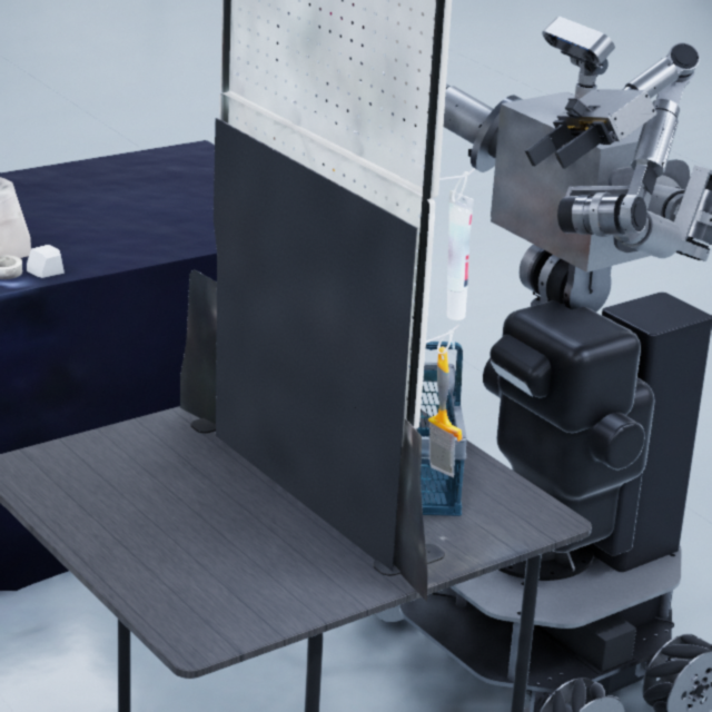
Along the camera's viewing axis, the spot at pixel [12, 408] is 4.16 metres out.
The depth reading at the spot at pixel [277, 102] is 3.17 metres.
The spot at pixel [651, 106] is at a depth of 2.92 metres.
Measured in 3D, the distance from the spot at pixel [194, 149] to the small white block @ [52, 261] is 0.90 metres.
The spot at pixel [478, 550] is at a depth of 3.20 metres.
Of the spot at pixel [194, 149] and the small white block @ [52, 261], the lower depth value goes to the small white block @ [52, 261].
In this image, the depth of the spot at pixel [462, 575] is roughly 3.13 metres.
